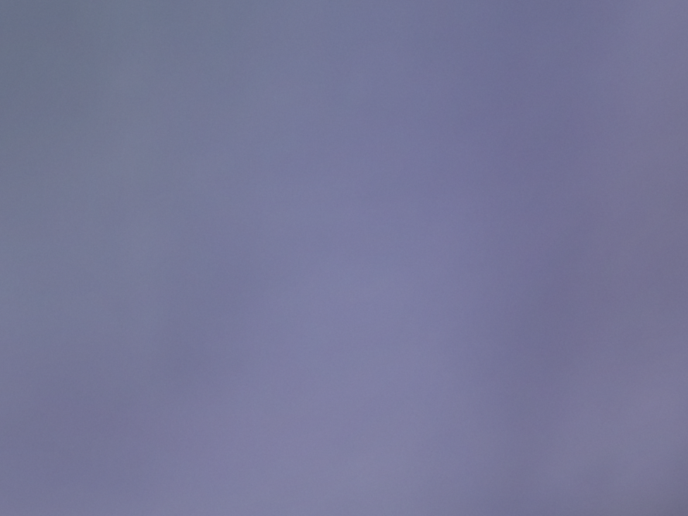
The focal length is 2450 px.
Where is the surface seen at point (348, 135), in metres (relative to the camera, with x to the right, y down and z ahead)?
(0.001, -0.033, 0.657)

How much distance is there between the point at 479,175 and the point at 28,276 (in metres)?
0.128

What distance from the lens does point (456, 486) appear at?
779mm

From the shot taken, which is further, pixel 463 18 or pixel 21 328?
pixel 21 328

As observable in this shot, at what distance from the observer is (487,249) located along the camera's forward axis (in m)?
0.700

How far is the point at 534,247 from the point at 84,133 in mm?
141

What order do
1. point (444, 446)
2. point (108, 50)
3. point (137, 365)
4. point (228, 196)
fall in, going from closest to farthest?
point (108, 50) → point (228, 196) → point (137, 365) → point (444, 446)

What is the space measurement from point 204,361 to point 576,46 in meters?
0.149

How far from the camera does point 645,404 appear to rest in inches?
30.14

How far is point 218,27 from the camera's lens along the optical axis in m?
0.621

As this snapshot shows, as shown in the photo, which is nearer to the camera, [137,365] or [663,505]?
[137,365]

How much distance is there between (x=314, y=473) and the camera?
761 mm

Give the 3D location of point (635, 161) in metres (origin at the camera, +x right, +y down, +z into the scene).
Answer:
(0.082, -0.027, 0.685)

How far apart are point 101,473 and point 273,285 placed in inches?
3.62

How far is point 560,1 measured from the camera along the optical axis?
63.6 cm

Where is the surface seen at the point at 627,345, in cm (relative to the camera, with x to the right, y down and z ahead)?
(8.6, 2.6, 74.3)

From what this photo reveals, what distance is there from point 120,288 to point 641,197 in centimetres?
15.0

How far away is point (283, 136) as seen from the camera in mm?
653

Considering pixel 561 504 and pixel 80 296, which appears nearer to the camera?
pixel 80 296

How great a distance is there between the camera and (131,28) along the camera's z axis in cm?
61.6

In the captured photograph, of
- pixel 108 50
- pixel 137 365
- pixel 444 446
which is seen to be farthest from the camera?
pixel 444 446

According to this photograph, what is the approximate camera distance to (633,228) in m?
0.705

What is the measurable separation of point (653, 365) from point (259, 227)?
0.147m
